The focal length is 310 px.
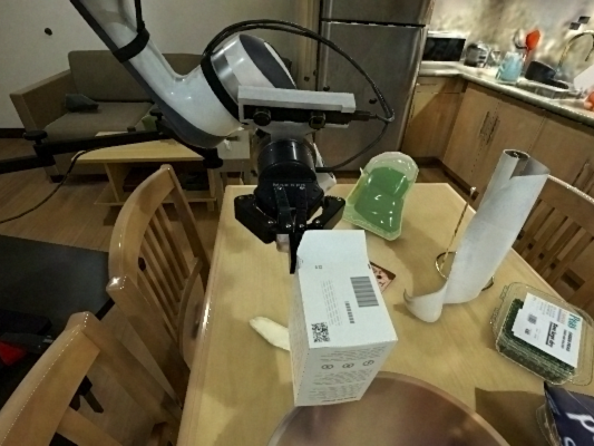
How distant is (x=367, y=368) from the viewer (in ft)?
0.863

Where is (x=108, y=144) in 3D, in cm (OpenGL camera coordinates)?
(-44.7, 18.7, -76.0)

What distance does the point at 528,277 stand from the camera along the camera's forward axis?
2.276 ft

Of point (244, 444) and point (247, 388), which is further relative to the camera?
point (247, 388)

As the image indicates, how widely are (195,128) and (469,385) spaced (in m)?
0.573

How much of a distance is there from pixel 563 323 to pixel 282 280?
51.9cm

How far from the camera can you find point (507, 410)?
0.459 m

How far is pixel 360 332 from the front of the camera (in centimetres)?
23.5

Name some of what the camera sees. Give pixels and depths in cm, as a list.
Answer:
- green plastic bag (385,180): 78.2 cm
- clear plastic container (564,357): 47.7 cm
- paper towel roll (494,236): 53.3 cm
- tea box (343,327): 23.7 cm

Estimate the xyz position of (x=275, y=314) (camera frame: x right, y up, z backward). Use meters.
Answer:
(-0.039, -0.175, -0.593)

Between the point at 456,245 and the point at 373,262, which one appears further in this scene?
the point at 456,245

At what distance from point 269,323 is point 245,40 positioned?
44.1 cm

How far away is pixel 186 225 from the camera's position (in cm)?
95.1

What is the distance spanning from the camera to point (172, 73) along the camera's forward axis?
1.405ft

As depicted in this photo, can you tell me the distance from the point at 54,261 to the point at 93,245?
1.432m

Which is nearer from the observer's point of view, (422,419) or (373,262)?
(422,419)

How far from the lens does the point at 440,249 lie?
2.515ft

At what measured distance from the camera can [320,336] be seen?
23.1 cm
